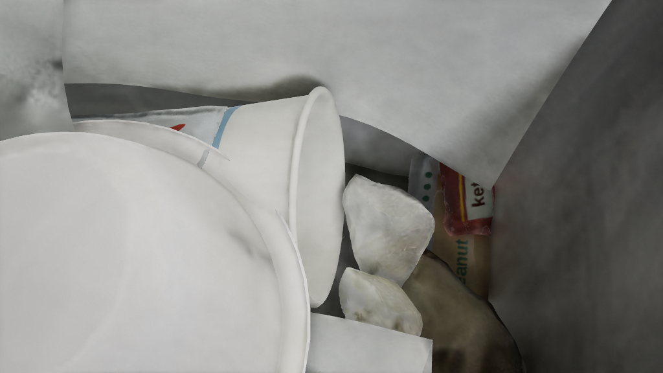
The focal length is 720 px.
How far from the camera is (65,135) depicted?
20.4 centimetres

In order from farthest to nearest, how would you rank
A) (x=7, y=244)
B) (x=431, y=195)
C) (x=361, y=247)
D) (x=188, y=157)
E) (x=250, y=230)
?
(x=431, y=195)
(x=361, y=247)
(x=188, y=157)
(x=250, y=230)
(x=7, y=244)

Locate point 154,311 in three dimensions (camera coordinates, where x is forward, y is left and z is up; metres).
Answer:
(0.185, 0.045, -0.032)

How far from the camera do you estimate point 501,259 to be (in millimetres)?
359

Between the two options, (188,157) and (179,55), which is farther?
(179,55)

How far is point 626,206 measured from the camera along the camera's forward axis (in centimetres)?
25.6

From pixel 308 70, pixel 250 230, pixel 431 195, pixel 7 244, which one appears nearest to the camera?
pixel 7 244

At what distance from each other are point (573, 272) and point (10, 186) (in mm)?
205

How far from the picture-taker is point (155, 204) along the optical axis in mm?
193

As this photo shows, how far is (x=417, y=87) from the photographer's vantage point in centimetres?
28.1

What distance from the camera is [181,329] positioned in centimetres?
19.1

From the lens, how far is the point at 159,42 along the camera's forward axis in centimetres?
28.7

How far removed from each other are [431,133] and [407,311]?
0.240 ft

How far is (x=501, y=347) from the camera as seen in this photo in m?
0.30

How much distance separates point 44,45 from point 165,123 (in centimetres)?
5.1

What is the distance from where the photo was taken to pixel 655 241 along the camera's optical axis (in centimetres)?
23.7

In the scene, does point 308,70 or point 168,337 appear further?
point 308,70

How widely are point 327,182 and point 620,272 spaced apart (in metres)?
0.14

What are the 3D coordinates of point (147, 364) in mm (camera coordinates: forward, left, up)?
(184, 47, -45)

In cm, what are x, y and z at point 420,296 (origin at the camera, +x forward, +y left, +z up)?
(30.9, -3.8, -4.7)

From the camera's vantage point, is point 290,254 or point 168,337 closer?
point 168,337

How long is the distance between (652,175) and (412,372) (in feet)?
0.35
